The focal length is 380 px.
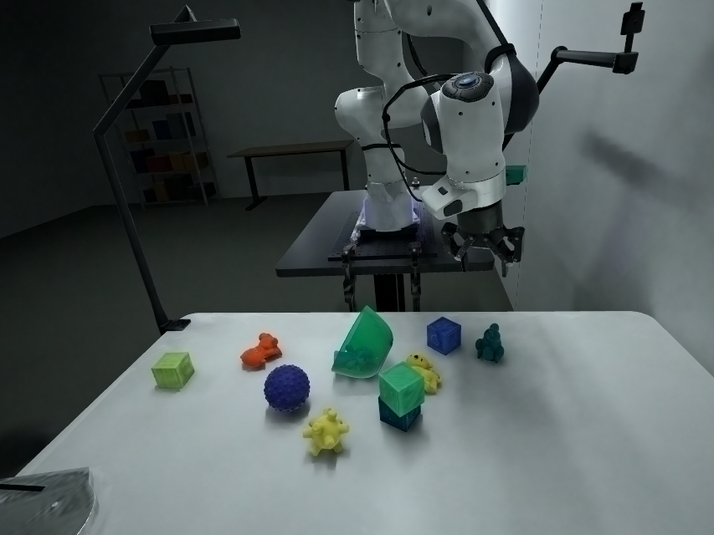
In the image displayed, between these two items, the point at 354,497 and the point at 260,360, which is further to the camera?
the point at 260,360

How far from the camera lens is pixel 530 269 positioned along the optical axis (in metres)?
1.91

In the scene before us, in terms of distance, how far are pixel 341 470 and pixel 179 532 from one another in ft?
0.77

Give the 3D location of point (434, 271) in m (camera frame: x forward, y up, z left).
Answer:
(1.001, -0.011, -0.205)

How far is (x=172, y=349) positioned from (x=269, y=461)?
1.527 ft

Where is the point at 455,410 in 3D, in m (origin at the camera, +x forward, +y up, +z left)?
(0.677, -0.258, -0.178)

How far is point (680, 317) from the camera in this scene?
0.78 metres

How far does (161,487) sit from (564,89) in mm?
1671

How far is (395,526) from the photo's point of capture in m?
0.51

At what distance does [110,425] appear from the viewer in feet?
2.39

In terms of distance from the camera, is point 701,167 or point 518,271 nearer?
point 701,167

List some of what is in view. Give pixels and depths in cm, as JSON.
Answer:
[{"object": "yellow spiky toy", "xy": [322, 436], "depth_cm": 59.9}, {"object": "blue cube", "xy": [444, 342], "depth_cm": 80.6}, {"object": "green bowl", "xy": [373, 337], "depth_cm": 71.7}, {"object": "orange toy", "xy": [263, 350], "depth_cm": 85.4}, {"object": "light green cube", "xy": [177, 370], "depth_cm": 78.9}, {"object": "teal toy", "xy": [491, 337], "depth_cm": 77.2}]

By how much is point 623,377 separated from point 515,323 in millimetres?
241

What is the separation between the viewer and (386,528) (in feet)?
1.66

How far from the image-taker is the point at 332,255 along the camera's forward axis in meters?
1.08

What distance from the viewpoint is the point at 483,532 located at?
1.602 ft

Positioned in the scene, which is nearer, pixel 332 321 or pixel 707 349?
pixel 707 349

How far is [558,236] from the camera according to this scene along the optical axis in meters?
1.49
